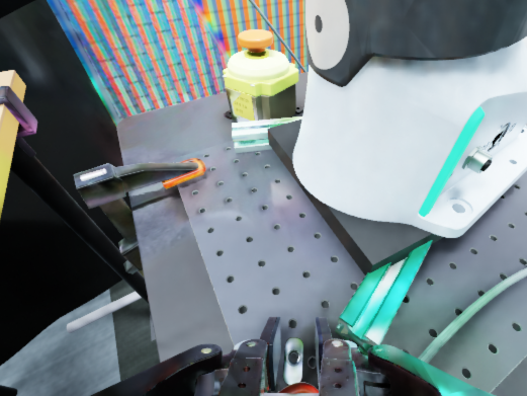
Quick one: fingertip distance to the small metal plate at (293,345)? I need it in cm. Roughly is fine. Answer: approximately 1 cm
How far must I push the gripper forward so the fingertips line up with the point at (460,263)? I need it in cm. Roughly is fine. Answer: approximately 4 cm
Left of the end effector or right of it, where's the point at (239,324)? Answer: left
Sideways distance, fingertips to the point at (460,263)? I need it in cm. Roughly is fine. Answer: 12 cm to the right
